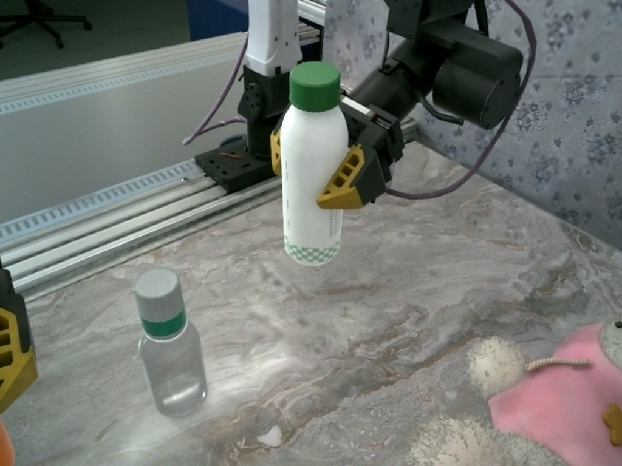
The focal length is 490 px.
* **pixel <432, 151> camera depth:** 850 millimetres.
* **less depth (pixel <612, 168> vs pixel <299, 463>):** Pixel <299, 463>.
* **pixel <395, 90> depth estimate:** 467 millimetres.
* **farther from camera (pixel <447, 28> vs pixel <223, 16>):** Pixel <223, 16>.
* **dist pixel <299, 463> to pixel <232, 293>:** 212 millimetres.
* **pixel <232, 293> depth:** 575 millimetres.
